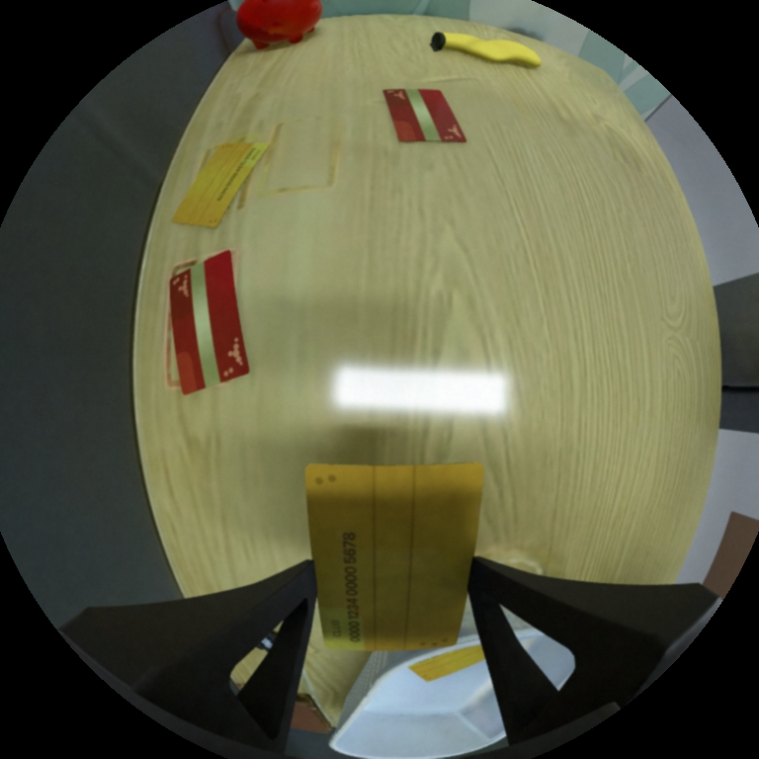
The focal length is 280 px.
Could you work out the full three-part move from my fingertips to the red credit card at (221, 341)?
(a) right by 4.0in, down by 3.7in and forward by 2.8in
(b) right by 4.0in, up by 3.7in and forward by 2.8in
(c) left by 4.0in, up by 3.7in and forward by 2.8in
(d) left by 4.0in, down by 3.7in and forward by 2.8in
(c)
